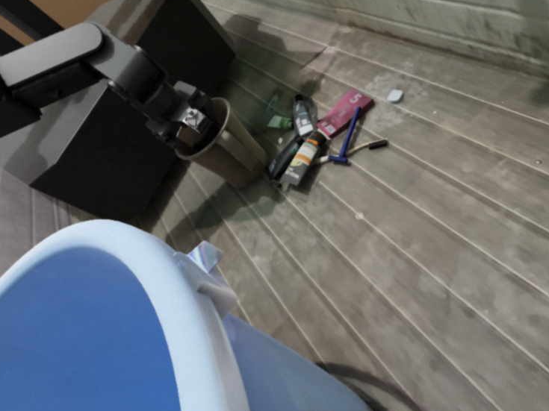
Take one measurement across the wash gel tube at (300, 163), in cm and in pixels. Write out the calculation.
Physical size ≈ 8.7 cm
Edge pixels: (288, 182), (314, 144)
Size in the image = √((314 - 288)² + (182 - 144)²) = 46 px
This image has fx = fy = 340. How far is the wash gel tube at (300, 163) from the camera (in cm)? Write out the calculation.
Depth = focal length · physical size / size in the image = 340 · 8.7 / 46 = 64.3 cm
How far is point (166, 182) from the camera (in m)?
0.923
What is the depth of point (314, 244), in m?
0.582
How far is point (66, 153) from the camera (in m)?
0.688
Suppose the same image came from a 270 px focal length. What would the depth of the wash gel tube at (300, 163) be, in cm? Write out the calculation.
Depth = focal length · physical size / size in the image = 270 · 8.7 / 46 = 51.1 cm
